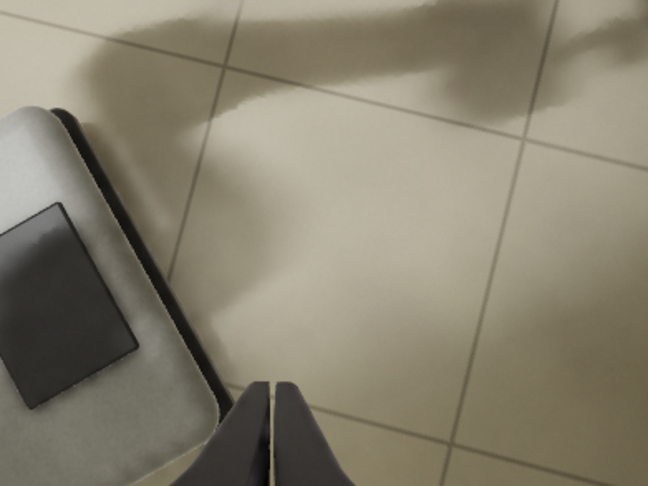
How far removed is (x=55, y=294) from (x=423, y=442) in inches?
21.58

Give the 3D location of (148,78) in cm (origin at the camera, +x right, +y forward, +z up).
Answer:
(-26.2, 103.5, 24.4)

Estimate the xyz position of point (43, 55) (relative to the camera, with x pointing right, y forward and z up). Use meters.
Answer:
(-0.420, 1.030, 0.281)

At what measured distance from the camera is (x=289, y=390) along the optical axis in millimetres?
109

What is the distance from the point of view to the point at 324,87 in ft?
3.427

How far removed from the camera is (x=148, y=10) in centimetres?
104.1

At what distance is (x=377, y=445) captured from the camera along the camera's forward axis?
3.341 ft

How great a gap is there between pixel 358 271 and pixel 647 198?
16.76 inches

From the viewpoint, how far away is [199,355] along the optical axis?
0.912 meters

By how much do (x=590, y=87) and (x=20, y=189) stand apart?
0.802 m

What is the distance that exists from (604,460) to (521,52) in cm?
59.3

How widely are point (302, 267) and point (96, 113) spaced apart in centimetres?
38.1

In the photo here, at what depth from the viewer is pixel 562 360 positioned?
1.036 m

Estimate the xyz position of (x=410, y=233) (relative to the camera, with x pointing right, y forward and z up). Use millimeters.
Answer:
(123, 1037, 15)

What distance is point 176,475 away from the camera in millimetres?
1004

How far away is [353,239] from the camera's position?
103.4 centimetres

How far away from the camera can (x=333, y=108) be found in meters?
1.043

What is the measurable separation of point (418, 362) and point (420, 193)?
0.798 ft
